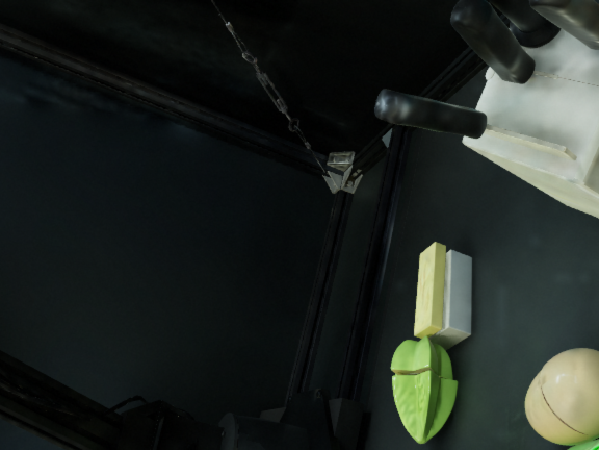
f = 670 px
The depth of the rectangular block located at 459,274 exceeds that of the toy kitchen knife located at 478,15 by 28 centimetres.
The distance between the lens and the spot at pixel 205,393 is 82 centimetres.
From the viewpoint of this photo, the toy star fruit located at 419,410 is 48 centimetres away.
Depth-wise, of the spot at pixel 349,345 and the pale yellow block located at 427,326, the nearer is the pale yellow block located at 427,326.
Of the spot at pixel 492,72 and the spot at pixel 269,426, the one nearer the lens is the spot at pixel 492,72.
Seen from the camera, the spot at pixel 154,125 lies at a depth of 88 centimetres.
